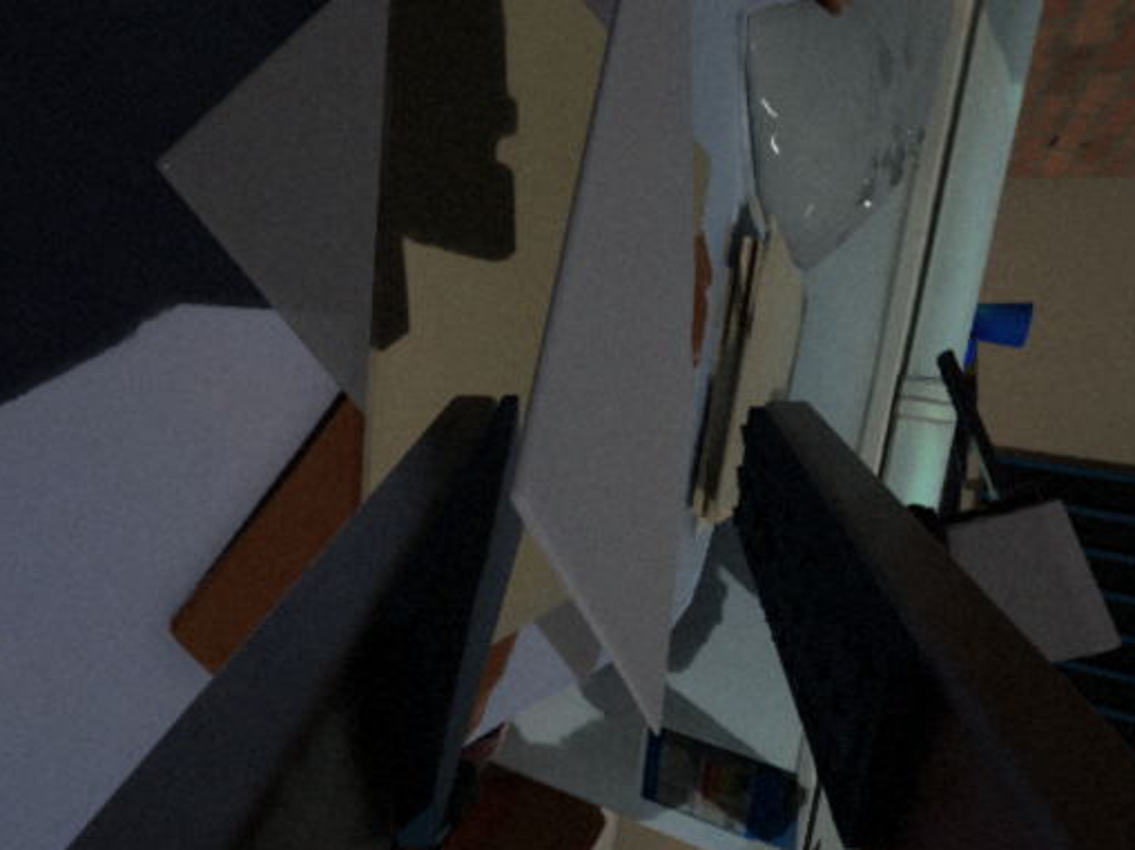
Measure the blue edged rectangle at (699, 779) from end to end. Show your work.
Actual size ≈ 16.8 cm
Edges: (646, 761), (798, 814)
Apparent size = √((798 − 646)² + (814 − 761)²) = 161 px
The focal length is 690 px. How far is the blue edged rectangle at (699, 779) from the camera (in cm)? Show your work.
Distance = focal length × actual size ÷ apparent size = 690 × 16.8 ÷ 161 = 72.0 cm
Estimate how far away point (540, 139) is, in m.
0.177
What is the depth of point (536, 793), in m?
1.690
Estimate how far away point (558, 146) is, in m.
0.186
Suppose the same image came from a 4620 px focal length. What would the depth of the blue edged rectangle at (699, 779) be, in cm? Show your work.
Distance = focal length × actual size ÷ apparent size = 4620 × 16.8 ÷ 161 = 482.1 cm
